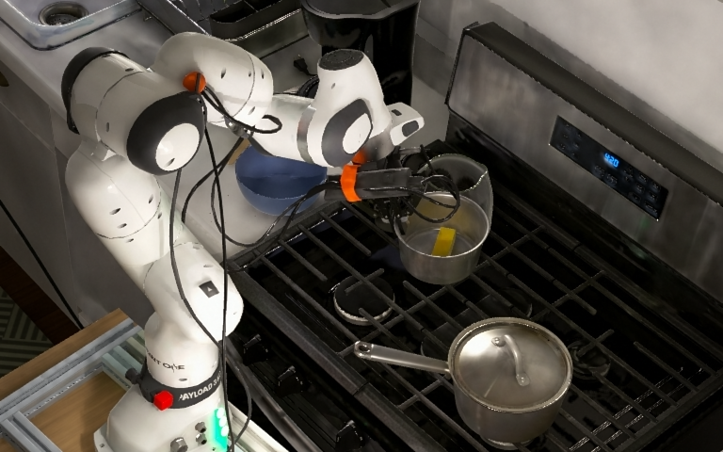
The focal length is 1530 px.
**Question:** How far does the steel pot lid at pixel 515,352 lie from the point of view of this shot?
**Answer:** roughly 2.36 m

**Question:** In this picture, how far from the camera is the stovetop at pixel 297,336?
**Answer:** roughly 2.57 m

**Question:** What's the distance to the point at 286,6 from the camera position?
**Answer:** roughly 3.07 m

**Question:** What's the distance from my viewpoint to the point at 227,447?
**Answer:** roughly 2.42 m

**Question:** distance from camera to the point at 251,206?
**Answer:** roughly 2.84 m

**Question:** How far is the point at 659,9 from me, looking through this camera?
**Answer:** roughly 2.57 m

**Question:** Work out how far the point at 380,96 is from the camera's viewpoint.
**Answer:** roughly 2.33 m

